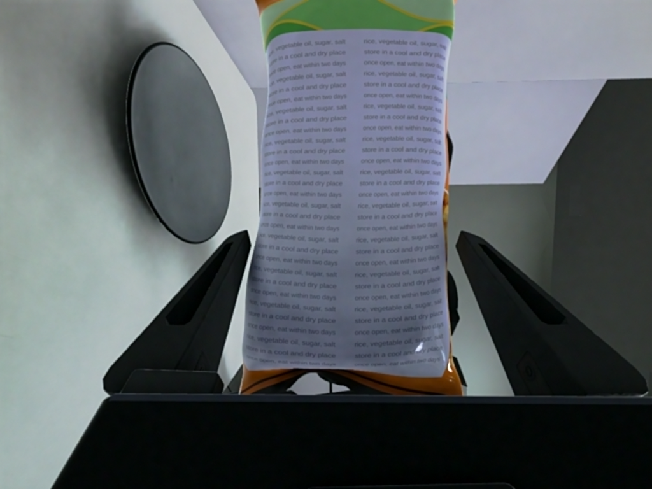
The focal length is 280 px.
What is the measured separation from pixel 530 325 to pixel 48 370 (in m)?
0.278

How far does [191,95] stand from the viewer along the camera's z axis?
1.189 feet

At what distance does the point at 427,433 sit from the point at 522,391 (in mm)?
58

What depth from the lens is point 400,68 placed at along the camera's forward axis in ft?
0.389

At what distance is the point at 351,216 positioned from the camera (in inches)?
4.50

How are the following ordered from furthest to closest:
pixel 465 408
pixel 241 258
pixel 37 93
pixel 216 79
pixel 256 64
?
pixel 256 64 > pixel 216 79 > pixel 37 93 > pixel 241 258 > pixel 465 408

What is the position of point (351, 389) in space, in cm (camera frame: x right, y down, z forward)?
(1.1, 6.2, 12.1)

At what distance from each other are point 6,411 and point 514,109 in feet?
4.199

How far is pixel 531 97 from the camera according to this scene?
0.933 meters

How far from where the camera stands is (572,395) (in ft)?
0.215

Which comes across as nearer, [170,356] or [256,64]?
[170,356]

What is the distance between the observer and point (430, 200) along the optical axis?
0.115 meters

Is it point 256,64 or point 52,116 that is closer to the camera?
point 52,116

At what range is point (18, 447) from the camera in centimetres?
17.3

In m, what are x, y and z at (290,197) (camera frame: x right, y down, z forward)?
(-0.015, -0.019, 0.116)

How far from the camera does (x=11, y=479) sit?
6.65 inches

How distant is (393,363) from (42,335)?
0.229 meters
